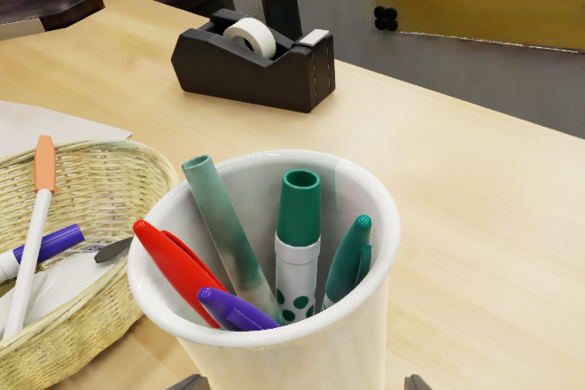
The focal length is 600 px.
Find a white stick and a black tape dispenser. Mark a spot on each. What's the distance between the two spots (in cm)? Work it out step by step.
White stick: at (22, 286), depth ≈ 32.8 cm
Black tape dispenser: at (272, 68), depth ≈ 48.8 cm
Offset in the image plane ≈ 18.8 cm
Depth offset = 48.8 - 32.8 = 16.0 cm
Straight-line distance = √(offset in the image plane² + depth offset²) = √(18.8² + 16.0²) = 24.7 cm
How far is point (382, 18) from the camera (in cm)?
127.2
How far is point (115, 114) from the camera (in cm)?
53.5
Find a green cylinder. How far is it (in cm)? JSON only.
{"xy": [243, 258], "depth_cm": 23.0}
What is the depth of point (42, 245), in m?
0.354
